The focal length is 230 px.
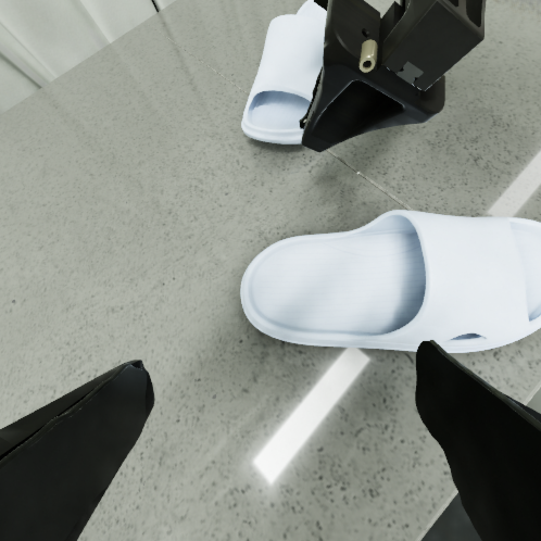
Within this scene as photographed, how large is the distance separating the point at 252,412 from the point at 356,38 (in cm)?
21.6

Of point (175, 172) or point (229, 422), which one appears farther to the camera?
point (175, 172)

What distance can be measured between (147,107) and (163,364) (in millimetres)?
299

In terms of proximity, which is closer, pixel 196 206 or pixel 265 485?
pixel 265 485

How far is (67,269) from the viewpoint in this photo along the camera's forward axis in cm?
24.7

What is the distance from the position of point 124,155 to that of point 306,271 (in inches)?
9.93

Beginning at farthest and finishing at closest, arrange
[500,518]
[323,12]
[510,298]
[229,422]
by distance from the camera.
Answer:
[323,12], [229,422], [510,298], [500,518]

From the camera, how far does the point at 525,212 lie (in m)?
0.181

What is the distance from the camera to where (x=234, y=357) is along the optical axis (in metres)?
0.195

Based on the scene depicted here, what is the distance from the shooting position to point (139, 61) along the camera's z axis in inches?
12.68

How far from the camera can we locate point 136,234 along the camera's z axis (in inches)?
9.64

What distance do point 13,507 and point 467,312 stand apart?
18.2 centimetres

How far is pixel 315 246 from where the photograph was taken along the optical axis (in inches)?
7.39

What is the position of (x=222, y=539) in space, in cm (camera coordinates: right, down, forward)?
(-3.0, 17.8, 16.5)

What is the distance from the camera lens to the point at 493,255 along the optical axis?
0.133 m

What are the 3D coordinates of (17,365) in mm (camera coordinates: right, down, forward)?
(-218, 82, 228)

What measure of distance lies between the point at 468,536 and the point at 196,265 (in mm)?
603

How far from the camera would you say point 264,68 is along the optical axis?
0.217 metres

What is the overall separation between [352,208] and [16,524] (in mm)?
229

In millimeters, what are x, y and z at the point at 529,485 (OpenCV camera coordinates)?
(50, 41, 42)

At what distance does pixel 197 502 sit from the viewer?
0.569ft

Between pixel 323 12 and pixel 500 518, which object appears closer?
pixel 500 518

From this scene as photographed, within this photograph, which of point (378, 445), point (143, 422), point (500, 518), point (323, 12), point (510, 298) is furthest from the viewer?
point (323, 12)
